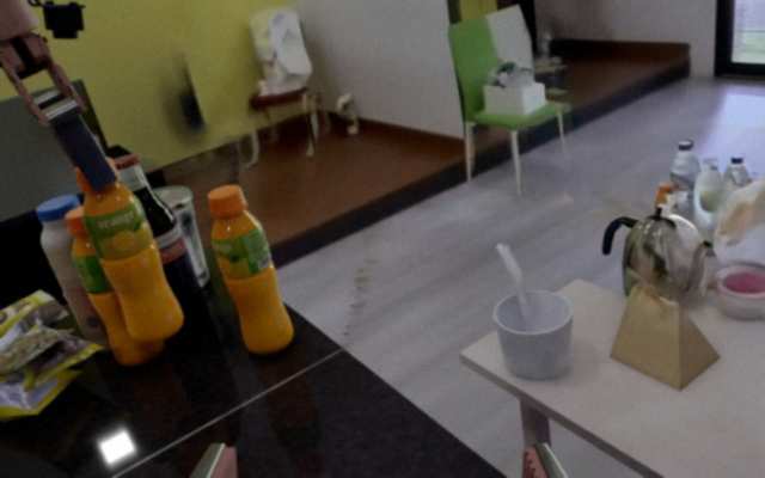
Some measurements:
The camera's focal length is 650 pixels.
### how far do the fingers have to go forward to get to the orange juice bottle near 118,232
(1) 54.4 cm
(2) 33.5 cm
(2)

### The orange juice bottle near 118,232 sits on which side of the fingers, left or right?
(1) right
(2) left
(2)

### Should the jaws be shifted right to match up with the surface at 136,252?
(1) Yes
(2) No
(2)

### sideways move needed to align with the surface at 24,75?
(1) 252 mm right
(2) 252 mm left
(2)

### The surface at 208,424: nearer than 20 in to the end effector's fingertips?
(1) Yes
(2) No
(1)

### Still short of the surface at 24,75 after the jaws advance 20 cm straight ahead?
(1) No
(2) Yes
(2)

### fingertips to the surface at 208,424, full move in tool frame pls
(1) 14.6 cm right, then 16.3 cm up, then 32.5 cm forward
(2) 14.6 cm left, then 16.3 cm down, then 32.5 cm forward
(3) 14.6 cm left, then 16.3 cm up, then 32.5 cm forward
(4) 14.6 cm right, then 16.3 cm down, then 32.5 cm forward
(2)

